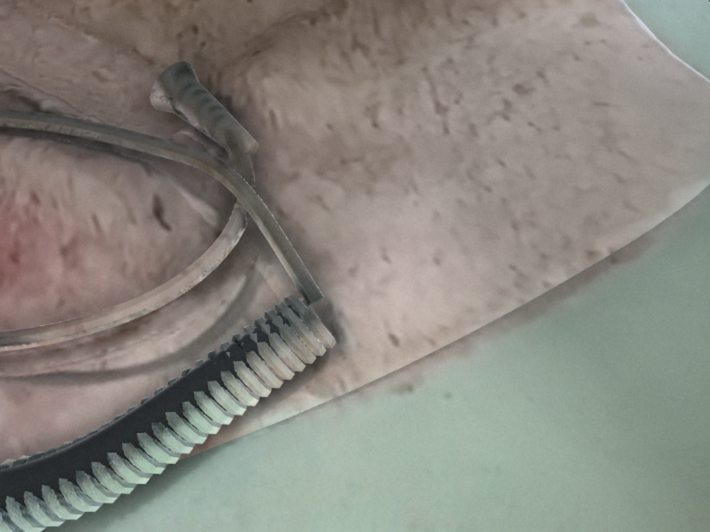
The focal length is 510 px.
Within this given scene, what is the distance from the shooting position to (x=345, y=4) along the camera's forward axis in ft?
0.523

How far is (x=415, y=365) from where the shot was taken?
0.139 meters

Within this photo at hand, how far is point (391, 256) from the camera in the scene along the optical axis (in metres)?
0.143

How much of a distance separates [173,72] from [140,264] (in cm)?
5.3

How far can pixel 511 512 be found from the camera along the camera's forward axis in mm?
130

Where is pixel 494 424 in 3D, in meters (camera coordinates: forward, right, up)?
(0.136, 0.037, -0.042)

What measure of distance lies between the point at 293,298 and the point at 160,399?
38 mm

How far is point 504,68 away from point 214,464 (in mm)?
143

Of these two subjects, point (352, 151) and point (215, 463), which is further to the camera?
point (352, 151)

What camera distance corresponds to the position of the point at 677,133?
15.8cm

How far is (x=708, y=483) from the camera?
13.4 centimetres

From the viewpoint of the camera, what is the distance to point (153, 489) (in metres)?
0.128

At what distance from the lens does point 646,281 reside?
148 millimetres

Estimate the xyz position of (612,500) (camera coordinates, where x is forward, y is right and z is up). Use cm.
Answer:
(13.2, 6.6, -6.0)

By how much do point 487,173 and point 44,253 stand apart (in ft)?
0.416

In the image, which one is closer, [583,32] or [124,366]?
[124,366]

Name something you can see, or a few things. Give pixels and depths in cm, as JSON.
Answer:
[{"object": "grey coiled cord", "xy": [91, 479], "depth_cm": 11.2}]
